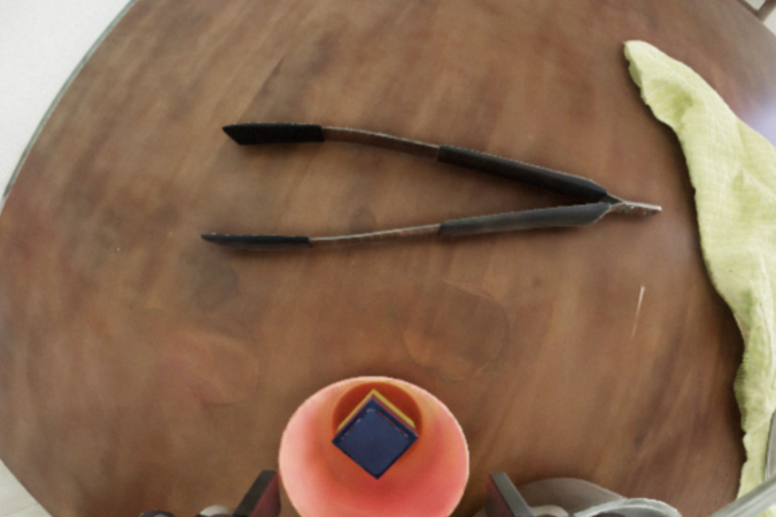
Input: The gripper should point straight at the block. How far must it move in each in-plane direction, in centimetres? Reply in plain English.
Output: About 0.4 cm to the left and 0.9 cm up.
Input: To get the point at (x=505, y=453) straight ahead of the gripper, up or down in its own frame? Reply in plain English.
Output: For pointing at the point at (x=505, y=453), the required vertical shift in the gripper frame is down.
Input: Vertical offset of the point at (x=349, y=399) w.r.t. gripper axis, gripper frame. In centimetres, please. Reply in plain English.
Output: Jog 1.5 cm up.
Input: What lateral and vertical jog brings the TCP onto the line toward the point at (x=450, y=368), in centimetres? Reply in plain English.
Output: 4.0 cm to the right and 3.2 cm up.
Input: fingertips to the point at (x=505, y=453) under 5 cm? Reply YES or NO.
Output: NO.
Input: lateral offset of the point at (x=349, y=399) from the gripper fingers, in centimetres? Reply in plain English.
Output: Roughly 2.2 cm to the left for the point at (x=349, y=399).
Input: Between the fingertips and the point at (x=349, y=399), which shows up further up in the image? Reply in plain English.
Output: The point at (x=349, y=399) is further up in the image.
